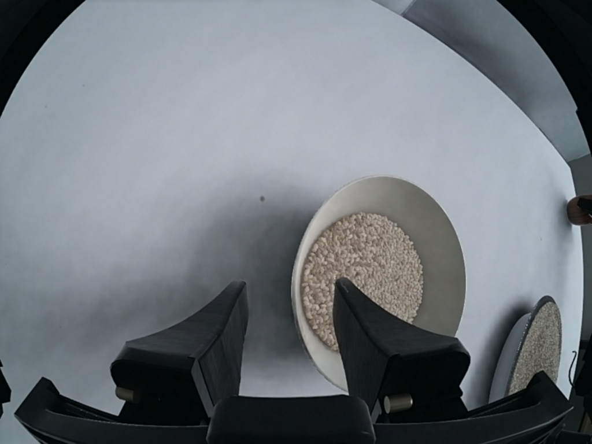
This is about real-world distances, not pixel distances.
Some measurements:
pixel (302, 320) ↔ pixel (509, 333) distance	0.32 m
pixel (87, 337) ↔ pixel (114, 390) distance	0.04 m
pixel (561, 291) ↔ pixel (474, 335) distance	0.38 m
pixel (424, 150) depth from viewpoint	0.25 m
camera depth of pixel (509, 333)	0.26 m
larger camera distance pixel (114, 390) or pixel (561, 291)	pixel (561, 291)
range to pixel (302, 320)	0.14 m
